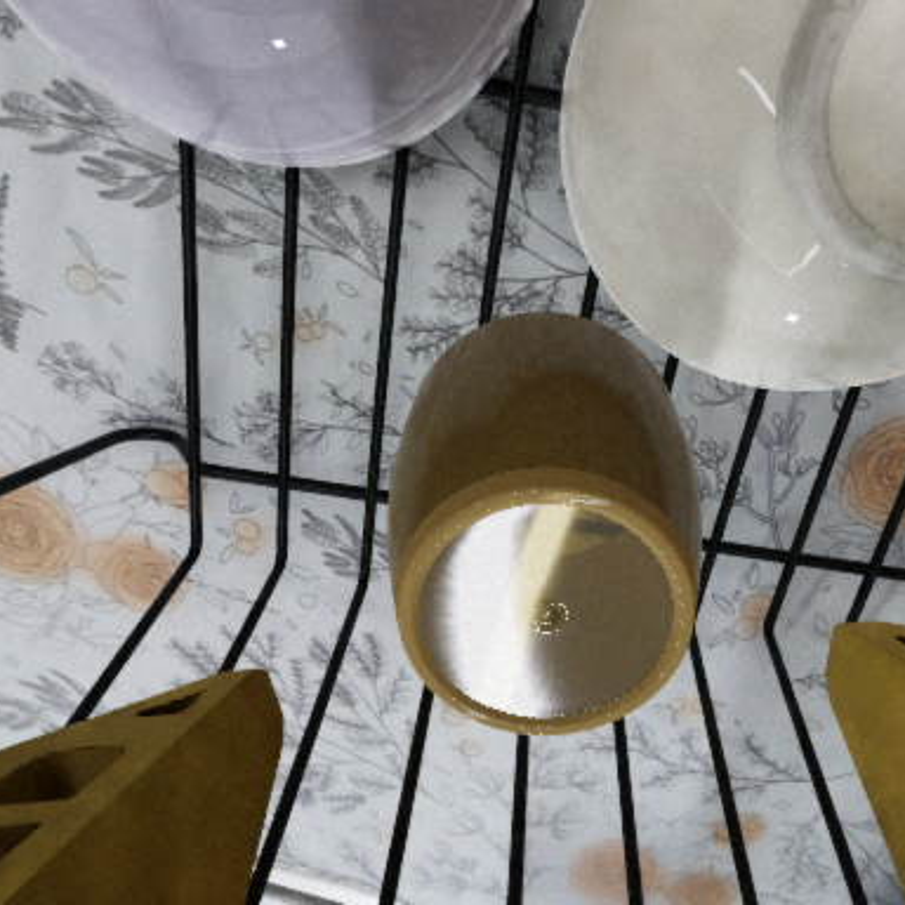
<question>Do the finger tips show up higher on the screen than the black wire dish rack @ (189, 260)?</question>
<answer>no</answer>
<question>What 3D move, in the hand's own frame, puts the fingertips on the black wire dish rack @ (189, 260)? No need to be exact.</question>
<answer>left: 9 cm, up: 4 cm and forward: 10 cm</answer>
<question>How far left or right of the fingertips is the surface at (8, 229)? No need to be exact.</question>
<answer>left: 15 cm</answer>
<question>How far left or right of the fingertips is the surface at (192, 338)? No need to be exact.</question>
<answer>left: 9 cm</answer>
